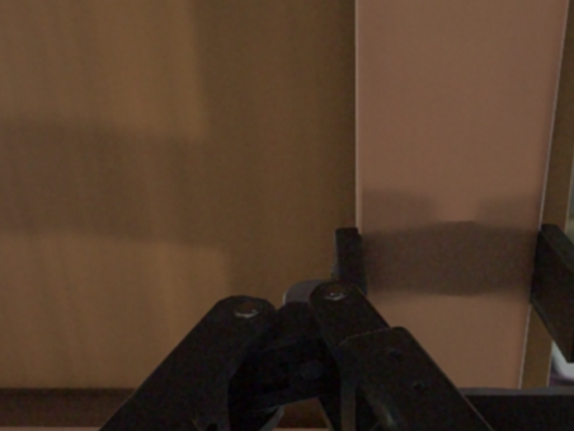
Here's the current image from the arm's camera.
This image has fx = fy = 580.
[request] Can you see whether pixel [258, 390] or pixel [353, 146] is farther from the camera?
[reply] Pixel [353, 146].
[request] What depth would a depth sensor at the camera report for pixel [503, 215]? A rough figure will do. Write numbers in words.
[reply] Six inches.
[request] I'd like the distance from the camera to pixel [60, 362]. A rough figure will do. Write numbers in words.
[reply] Eight inches.
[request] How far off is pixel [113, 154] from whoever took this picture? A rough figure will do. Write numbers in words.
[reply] Seven inches.
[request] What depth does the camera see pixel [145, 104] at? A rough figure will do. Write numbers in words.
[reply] Seven inches.
